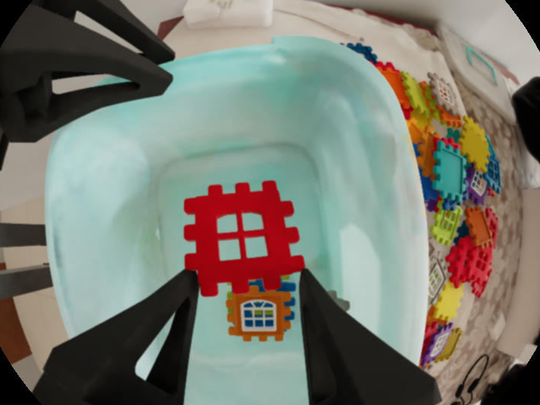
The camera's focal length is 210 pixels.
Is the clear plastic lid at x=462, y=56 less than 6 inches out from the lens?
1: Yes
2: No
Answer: 2: No
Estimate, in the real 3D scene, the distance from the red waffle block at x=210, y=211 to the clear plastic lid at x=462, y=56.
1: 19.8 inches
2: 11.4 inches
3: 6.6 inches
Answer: 1: 19.8 inches
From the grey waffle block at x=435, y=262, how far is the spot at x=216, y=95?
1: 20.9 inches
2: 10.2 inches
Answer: 2: 10.2 inches
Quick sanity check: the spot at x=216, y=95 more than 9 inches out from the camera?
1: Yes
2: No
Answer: 2: No
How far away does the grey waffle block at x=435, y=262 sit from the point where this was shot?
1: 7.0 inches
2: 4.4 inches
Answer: 1: 7.0 inches
